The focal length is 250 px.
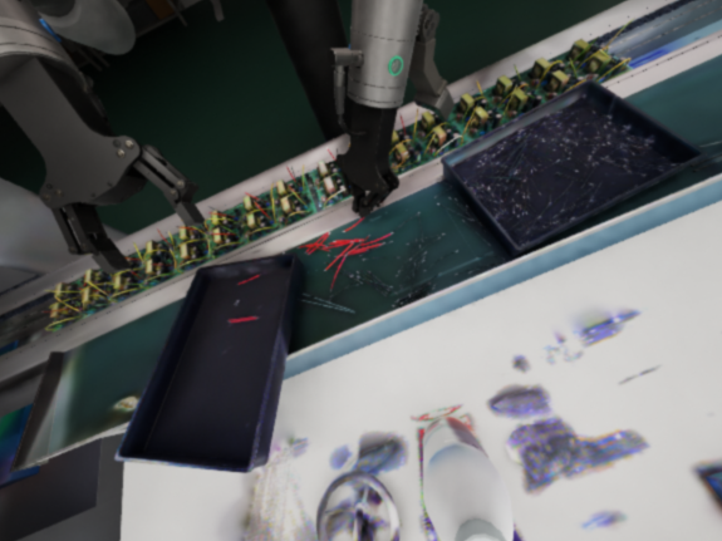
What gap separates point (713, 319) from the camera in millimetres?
295

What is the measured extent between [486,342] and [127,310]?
587 mm

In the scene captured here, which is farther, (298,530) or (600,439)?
(298,530)

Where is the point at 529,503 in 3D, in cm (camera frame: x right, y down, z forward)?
(19.6, 27.1, 27.8)

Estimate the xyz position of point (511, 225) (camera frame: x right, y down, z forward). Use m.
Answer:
(0.193, -0.056, 0.309)

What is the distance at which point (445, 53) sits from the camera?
1.65 metres

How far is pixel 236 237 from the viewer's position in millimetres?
439

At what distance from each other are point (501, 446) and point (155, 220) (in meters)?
2.20

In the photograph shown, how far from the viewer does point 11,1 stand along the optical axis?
184mm

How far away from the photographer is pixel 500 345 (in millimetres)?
342

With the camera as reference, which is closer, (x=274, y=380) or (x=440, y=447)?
(x=440, y=447)

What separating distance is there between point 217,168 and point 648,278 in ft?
7.00

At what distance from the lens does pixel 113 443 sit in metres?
0.69

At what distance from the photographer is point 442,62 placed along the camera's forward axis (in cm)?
162.4

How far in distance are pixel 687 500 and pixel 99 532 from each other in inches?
42.90

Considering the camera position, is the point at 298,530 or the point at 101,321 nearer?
the point at 298,530

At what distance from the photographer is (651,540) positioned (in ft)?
0.81
